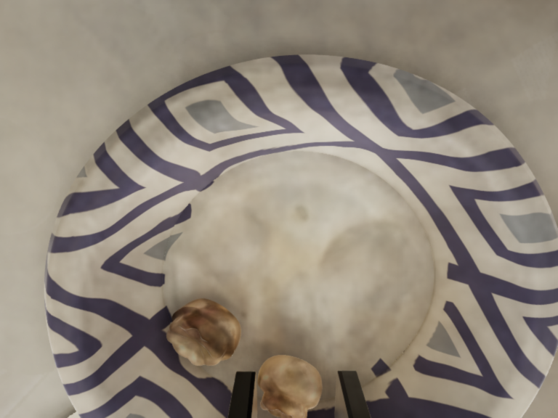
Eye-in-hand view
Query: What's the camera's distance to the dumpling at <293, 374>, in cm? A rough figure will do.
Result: 12 cm
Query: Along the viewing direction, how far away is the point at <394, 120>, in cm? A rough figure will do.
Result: 8 cm
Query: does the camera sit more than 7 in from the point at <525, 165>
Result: No
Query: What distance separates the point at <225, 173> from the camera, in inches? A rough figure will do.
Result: 5 in
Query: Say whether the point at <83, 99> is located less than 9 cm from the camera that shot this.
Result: No
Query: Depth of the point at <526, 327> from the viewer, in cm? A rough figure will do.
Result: 10 cm
